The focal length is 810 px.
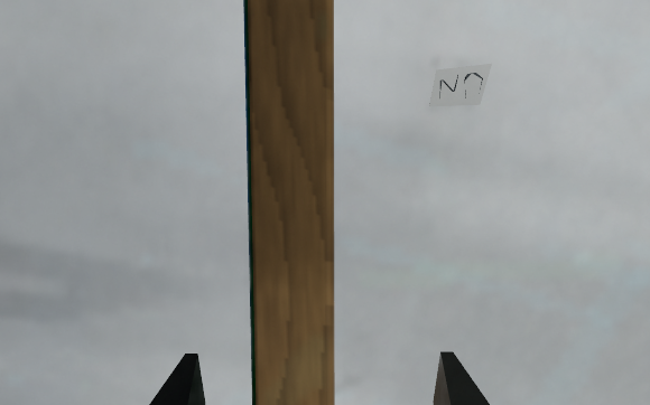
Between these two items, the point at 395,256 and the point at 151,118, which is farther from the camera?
the point at 395,256

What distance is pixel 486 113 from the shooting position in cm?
27.8

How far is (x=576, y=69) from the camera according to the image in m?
0.281

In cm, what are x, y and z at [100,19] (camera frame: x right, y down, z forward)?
(-6.9, -5.6, 24.7)

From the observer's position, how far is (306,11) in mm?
71

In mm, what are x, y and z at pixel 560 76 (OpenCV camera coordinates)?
(82, -44, 281)

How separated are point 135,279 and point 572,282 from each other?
0.156 metres

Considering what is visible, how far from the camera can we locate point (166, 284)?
0.873 ft

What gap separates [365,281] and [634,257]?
4.05 inches

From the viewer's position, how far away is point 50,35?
245 millimetres

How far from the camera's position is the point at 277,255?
7.5 cm

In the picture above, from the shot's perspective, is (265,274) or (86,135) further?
(86,135)

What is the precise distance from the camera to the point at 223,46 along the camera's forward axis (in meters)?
0.256

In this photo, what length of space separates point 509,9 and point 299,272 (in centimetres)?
22.0

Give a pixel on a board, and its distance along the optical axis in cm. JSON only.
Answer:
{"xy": [296, 234], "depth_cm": 7.4}

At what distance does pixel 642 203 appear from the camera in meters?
0.296

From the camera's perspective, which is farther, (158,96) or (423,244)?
(423,244)
